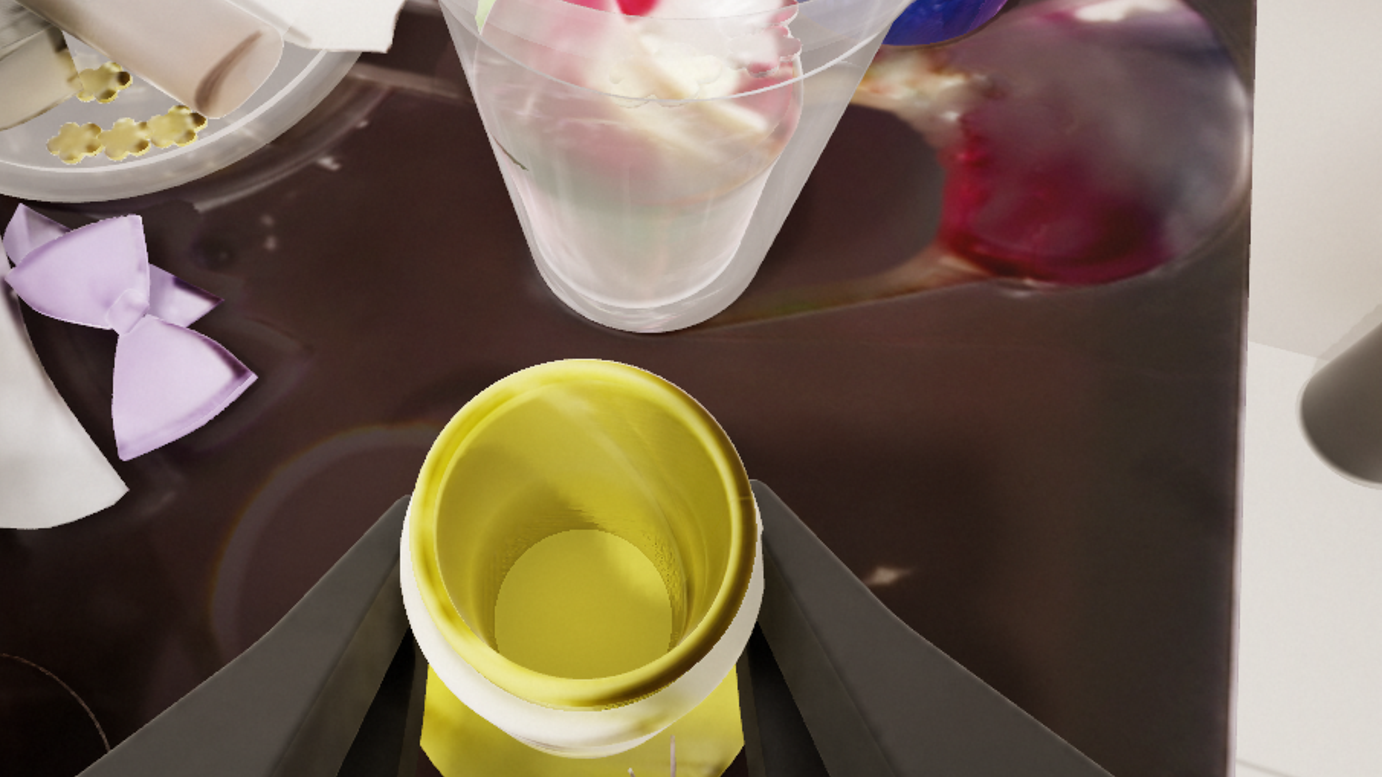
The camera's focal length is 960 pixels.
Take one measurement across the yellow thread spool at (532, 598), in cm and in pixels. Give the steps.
True span ~ 3.3 cm
Edges: (403, 598), (761, 598)
Apparent span = 761 - 403 = 358 px
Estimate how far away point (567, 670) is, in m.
0.14
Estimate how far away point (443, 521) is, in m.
0.09
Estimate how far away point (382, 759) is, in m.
0.10
